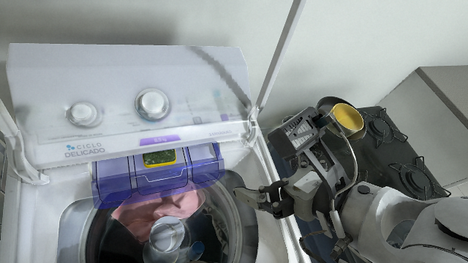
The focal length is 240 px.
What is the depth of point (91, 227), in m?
0.556
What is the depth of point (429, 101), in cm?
118.0
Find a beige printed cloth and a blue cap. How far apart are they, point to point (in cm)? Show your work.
Beige printed cloth: at (212, 215), depth ~ 76.8 cm
Blue cap: at (197, 246), depth ~ 74.7 cm
Difference in the image plane ~ 9.9 cm
Depth difference = 76.8 - 74.7 = 2.1 cm
Total distance = sqrt(difference in the image plane**2 + depth difference**2) = sqrt(9.9**2 + 2.1**2) = 10.1 cm
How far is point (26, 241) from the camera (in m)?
0.407
